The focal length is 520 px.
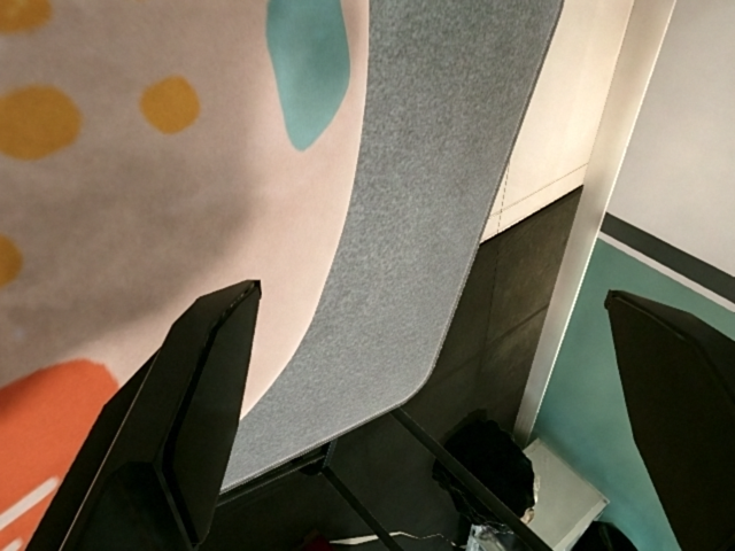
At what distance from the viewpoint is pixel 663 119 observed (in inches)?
52.67

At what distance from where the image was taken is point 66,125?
0.299ft

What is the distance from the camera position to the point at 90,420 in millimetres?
122

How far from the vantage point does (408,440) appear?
5.979 ft

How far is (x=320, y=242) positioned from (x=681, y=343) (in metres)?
0.138

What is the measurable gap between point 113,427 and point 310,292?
0.155 meters

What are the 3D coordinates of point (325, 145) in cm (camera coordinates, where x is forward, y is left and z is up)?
(17.0, 1.4, 4.3)

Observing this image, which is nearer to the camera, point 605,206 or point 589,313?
point 605,206

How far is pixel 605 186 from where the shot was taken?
155.0 cm

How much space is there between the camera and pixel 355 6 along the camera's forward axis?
17.8 cm

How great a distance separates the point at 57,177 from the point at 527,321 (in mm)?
1959

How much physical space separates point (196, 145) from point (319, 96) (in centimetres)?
5.8

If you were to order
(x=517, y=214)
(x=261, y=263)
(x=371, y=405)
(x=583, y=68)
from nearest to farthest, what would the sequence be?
(x=261, y=263) → (x=371, y=405) → (x=583, y=68) → (x=517, y=214)

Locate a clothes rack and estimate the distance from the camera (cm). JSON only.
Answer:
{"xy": [511, 522], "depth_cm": 83.5}

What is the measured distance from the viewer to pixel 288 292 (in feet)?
0.628

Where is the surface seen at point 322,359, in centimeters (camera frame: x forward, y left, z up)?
(56.4, 5.0, -9.2)

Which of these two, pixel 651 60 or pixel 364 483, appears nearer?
pixel 651 60

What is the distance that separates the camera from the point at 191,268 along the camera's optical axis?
124mm
